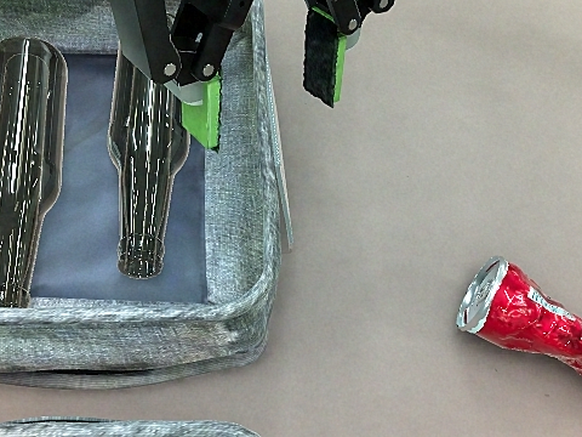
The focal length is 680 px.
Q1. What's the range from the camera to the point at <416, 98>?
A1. 539 mm

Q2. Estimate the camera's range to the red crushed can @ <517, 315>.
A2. 387 mm

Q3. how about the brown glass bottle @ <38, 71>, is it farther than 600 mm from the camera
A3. No

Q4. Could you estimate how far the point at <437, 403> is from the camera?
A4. 399 mm

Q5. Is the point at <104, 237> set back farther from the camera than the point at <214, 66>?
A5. Yes

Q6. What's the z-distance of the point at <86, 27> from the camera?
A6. 496 mm

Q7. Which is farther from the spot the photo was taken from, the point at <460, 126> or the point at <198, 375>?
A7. The point at <460, 126>

